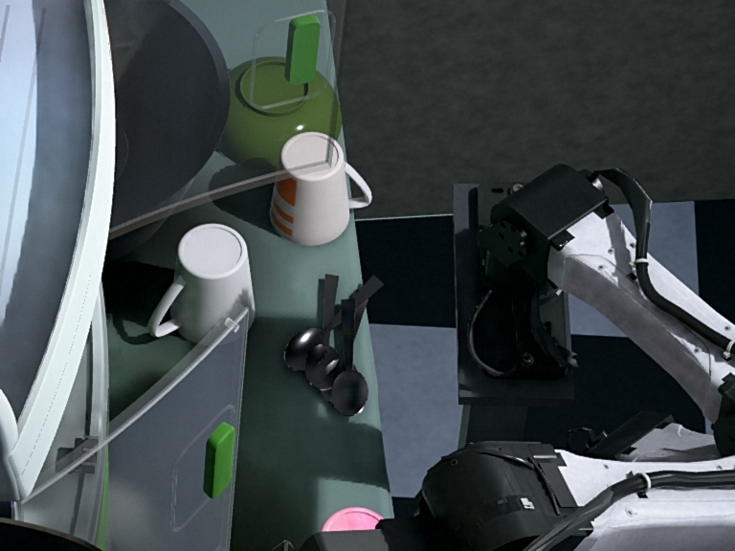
Input: Can you tell how far the dark spoons located at (339,392) is from the camera, in feet? Digits only.
Output: 8.2
Input: What depth would a depth sensor at the camera report for the white mug located at (199,303), in feet? Digits only.
Output: 8.2
Input: At what distance from the camera does pixel (527,429) appear, in feet? Digits only.
Output: 11.5
Input: Say how far the white mug located at (199,303) is from the dark spoons located at (339,392). Measure in feet. Digits only.
Output: 0.5
Input: Give the range difference of pixel (618,391) relative to pixel (210,297). Measure in feet. Digits only.
Output: 3.5
Input: Please tell me the depth of pixel (704,398) as seen from the camera. Measure in feet. Digits only.
Output: 6.6
